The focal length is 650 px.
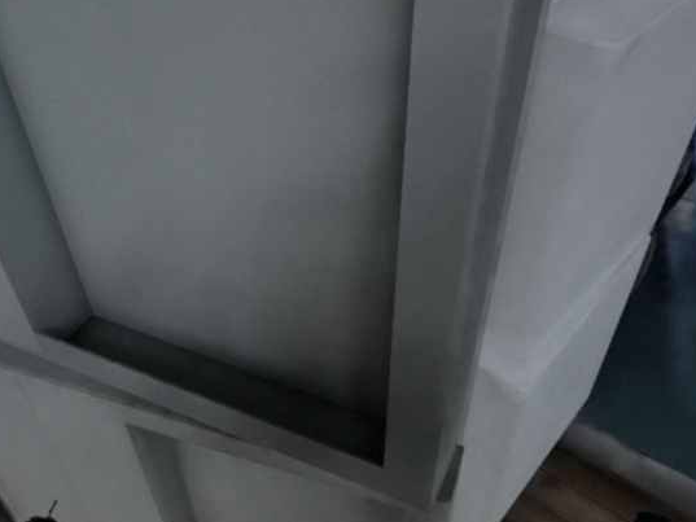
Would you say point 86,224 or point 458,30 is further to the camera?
point 86,224

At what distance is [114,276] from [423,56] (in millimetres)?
123

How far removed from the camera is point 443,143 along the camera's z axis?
8.7 centimetres

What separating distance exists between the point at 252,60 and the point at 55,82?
0.052 meters

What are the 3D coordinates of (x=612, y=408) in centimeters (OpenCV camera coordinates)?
(63.2, 35.5, 154.0)

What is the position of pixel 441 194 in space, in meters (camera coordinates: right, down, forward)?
(0.013, -0.009, 0.092)

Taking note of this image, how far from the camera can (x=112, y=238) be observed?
0.546 ft

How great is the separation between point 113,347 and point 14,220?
4.5 centimetres

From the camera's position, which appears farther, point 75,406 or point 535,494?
point 535,494

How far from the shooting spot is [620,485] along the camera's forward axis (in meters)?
1.495

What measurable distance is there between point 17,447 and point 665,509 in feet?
4.959

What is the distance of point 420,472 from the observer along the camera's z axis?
0.441 ft

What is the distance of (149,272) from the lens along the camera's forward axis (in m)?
0.168

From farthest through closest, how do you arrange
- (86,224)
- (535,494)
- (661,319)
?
(661,319) > (535,494) > (86,224)

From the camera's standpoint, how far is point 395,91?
108 mm

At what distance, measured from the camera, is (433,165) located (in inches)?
3.54

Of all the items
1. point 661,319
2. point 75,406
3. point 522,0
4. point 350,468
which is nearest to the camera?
point 522,0

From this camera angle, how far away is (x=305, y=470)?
0.656ft

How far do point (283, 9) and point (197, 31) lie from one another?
0.062 feet

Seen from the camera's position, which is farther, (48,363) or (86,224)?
(48,363)

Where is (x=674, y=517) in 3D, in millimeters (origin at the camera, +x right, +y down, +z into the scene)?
(733, 577, 1431)

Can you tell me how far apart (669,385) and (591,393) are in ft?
0.654

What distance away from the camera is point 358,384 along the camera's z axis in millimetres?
159
